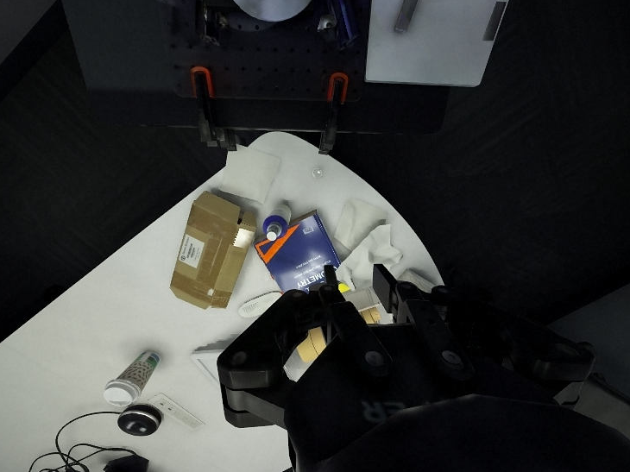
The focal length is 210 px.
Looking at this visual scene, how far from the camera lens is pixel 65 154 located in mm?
1114

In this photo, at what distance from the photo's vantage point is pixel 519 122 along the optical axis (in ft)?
3.938

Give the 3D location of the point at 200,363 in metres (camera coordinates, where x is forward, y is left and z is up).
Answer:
(0.677, 0.375, -0.421)

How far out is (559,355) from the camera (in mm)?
74

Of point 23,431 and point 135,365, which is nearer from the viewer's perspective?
point 135,365

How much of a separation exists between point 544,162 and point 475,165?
42.9 centimetres

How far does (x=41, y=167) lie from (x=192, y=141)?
2.713ft

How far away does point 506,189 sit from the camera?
131.9cm

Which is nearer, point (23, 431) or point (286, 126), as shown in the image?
point (286, 126)

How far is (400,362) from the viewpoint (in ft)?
0.243

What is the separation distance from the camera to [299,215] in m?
0.560

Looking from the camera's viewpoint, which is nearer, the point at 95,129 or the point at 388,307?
the point at 388,307

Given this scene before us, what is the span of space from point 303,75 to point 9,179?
1832 millimetres

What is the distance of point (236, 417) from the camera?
0.244 feet

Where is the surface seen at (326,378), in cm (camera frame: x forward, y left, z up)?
(6.9, -0.4, -4.8)

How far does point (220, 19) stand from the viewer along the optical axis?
305 millimetres

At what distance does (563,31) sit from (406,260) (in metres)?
1.532
